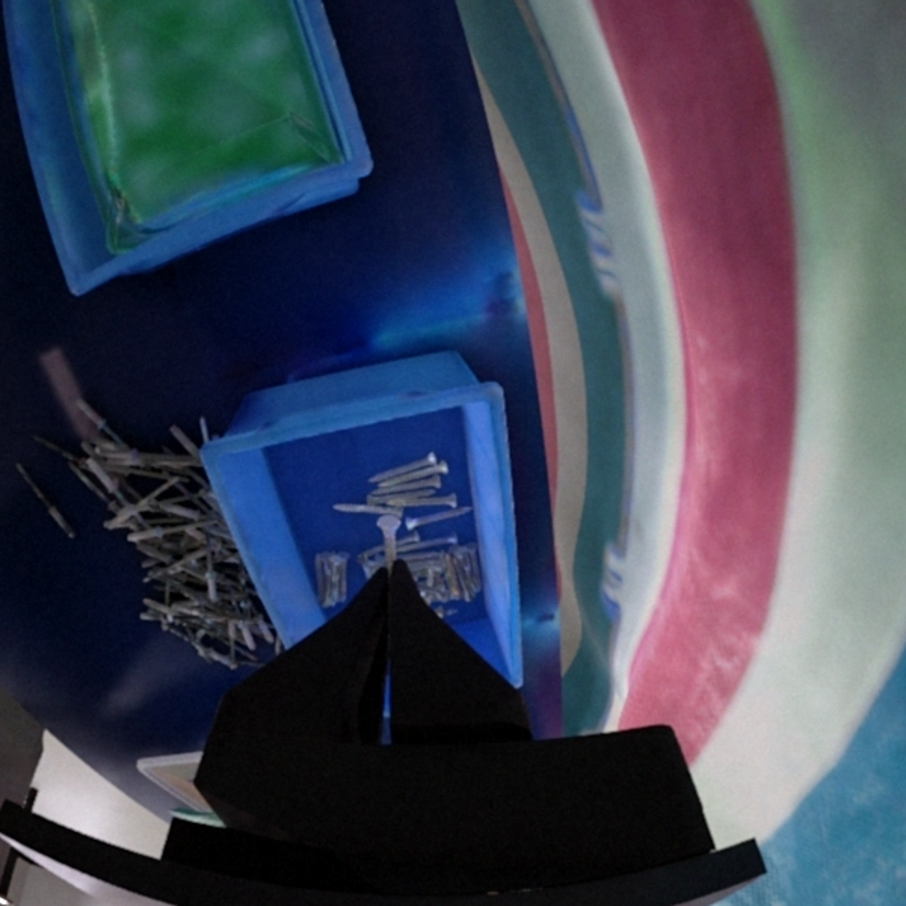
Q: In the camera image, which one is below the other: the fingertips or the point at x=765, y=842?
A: The point at x=765, y=842.
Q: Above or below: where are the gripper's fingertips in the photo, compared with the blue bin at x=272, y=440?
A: Below.
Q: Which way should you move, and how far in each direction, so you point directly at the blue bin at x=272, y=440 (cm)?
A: Left: 3.5 centimeters, up: 3.7 centimeters.
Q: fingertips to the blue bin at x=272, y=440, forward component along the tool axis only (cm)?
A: 1.8 centimeters.
